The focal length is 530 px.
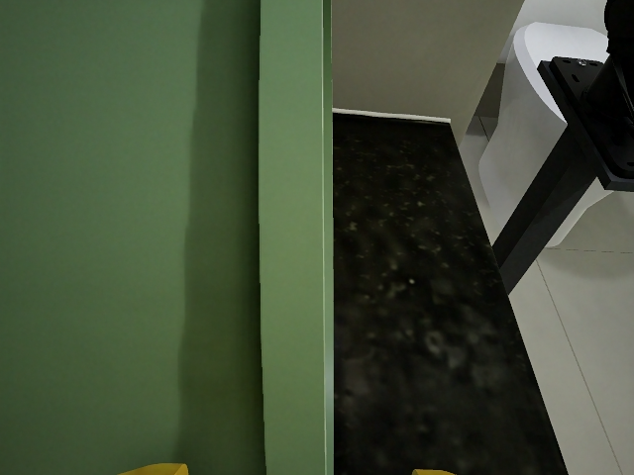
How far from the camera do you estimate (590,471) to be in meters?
1.109

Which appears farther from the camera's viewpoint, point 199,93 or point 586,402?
point 586,402

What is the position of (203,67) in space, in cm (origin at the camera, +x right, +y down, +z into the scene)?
(-2.1, -3.1, 9.7)

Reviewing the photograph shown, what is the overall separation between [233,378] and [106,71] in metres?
0.062

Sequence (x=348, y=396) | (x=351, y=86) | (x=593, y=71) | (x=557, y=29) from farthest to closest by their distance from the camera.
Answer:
(x=557, y=29) > (x=593, y=71) > (x=351, y=86) > (x=348, y=396)

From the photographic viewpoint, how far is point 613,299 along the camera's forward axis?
4.685ft

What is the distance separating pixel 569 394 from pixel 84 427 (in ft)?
4.327

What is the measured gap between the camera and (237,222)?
9.3cm

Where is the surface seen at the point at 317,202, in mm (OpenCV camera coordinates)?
(0, -5, 82)

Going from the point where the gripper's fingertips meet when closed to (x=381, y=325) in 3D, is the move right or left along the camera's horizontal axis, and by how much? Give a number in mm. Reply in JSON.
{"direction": "right", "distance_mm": 51}

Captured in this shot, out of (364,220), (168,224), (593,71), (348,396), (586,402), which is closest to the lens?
(168,224)

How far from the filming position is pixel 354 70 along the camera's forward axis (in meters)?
0.515

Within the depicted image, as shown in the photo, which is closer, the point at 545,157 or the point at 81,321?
the point at 81,321

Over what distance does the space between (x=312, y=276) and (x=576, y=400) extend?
4.356 ft

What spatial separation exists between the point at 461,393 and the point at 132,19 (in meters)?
0.329

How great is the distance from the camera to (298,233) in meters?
0.082

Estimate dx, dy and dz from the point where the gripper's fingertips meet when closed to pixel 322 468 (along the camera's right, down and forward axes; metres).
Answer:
(0.004, -0.004, -0.001)

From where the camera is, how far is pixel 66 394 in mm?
103

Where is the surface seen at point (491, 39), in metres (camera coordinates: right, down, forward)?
(0.164, -0.186, 0.497)

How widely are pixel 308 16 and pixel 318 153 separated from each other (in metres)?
0.023

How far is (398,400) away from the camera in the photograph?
35.2cm

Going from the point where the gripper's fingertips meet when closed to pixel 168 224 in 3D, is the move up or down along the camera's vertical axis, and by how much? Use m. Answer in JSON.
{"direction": "up", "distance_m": 0.045}

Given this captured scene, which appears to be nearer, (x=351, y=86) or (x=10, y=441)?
(x=10, y=441)

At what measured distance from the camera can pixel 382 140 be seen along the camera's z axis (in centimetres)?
53.0

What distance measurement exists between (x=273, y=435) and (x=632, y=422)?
54.24 inches

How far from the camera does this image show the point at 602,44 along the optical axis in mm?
1422

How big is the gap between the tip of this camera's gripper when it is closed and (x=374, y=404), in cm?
27.0
